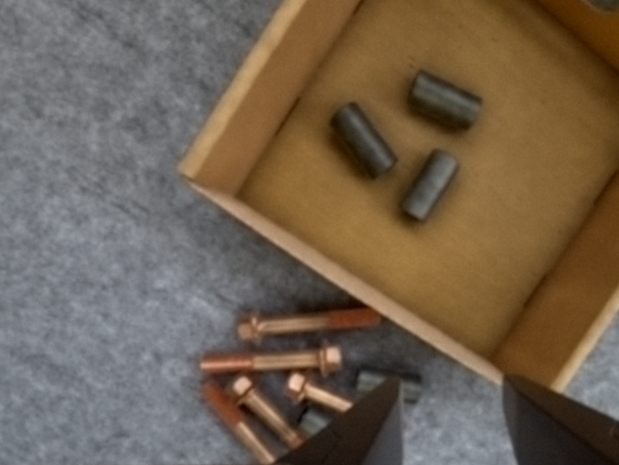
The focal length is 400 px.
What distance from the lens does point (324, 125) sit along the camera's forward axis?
22.1 centimetres

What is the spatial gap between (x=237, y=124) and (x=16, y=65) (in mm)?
132

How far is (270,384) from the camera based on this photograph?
0.228m

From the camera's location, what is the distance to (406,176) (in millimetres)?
217

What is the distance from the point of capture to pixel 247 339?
21.4 cm

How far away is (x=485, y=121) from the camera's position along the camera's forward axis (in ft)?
0.696

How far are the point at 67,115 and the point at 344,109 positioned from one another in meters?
0.137

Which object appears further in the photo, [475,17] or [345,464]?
[475,17]

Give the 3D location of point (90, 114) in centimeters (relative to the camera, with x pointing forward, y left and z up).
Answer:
(23.6, 10.0, 5.4)

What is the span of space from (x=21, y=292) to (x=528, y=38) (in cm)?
29.8

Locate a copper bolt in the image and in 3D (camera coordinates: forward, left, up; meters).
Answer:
(257, 323), at (0.212, 0.022, -0.049)

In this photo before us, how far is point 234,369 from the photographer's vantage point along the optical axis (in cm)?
21.9

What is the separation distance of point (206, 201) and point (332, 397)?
12.4 cm

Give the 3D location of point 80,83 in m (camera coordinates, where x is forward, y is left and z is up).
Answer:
(0.237, 0.104, 0.069)

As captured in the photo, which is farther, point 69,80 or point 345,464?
point 69,80

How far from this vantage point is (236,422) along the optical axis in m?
0.218

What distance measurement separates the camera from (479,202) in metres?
0.212

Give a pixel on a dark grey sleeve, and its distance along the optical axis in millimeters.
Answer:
(425, 183), 199 millimeters
